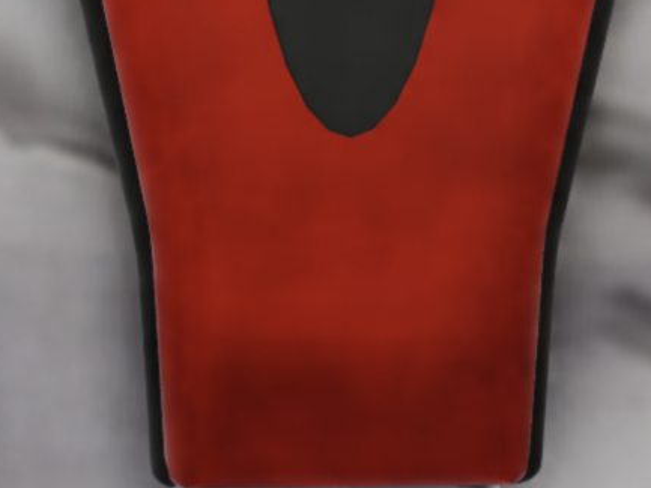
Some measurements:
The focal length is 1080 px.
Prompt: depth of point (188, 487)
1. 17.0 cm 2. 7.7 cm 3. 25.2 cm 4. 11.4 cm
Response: 2. 7.7 cm

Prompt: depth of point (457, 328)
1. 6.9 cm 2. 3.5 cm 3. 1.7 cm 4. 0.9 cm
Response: 1. 6.9 cm

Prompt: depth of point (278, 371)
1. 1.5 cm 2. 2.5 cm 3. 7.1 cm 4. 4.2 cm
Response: 3. 7.1 cm

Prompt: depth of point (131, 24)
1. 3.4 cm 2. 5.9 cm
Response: 2. 5.9 cm

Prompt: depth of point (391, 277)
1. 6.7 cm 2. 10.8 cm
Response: 1. 6.7 cm

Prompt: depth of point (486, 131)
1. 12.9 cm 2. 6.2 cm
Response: 2. 6.2 cm

